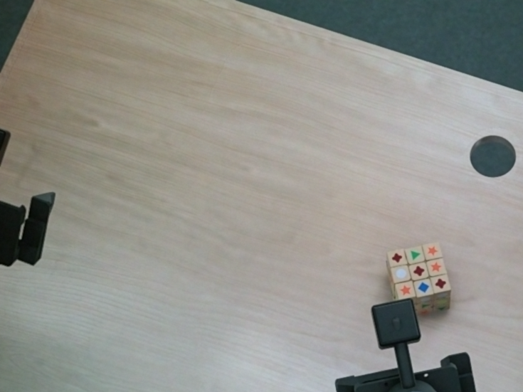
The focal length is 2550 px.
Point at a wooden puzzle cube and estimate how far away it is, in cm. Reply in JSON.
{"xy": [427, 293], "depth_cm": 266.4}
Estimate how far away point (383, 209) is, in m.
2.765
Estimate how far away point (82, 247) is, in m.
2.756
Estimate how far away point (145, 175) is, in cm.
278.8
